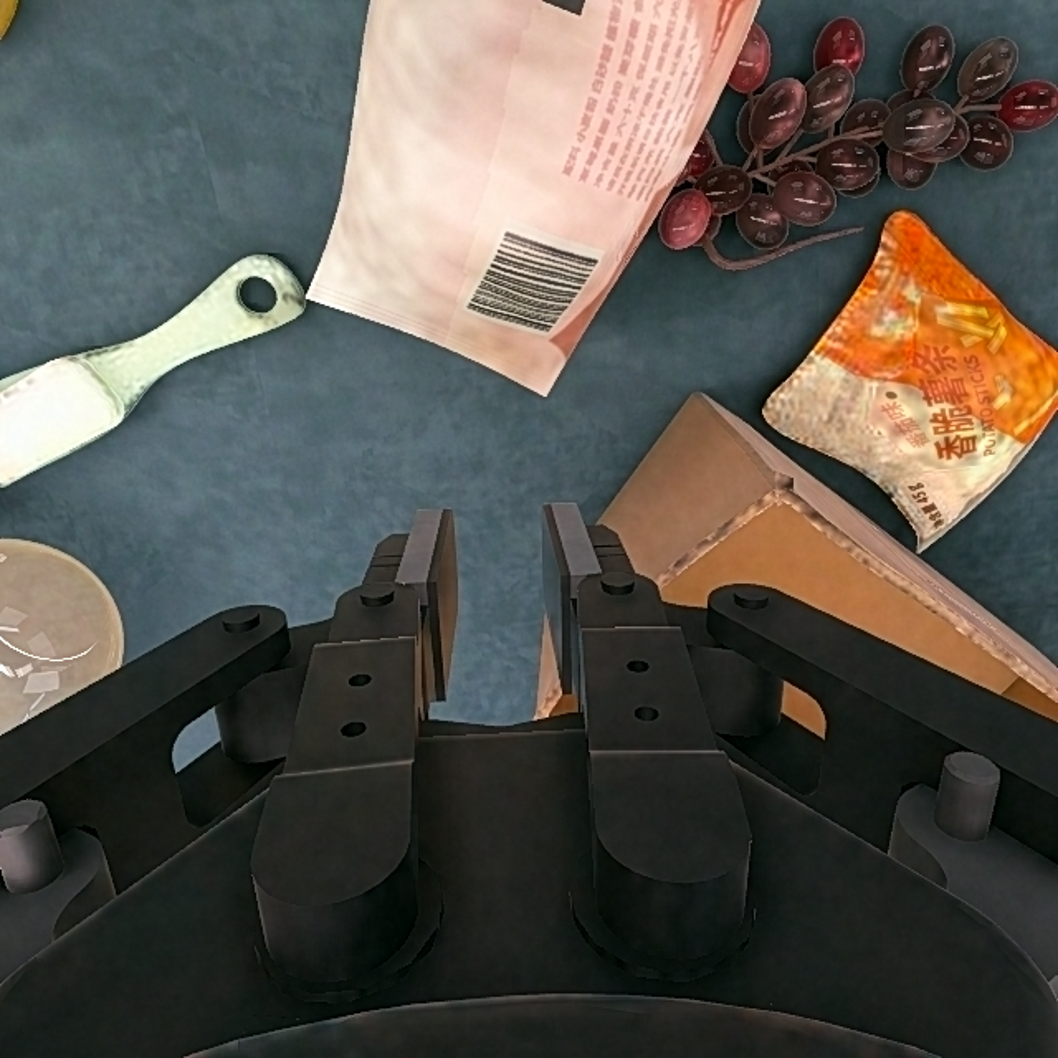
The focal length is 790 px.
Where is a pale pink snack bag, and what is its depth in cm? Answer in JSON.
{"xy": [506, 136], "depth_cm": 21.4}
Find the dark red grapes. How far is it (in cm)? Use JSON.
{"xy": [696, 212], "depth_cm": 29.1}
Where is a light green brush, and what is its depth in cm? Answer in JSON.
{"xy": [50, 424], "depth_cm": 31.9}
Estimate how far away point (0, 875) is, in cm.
7.8
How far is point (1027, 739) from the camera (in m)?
0.082
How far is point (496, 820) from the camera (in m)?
0.075
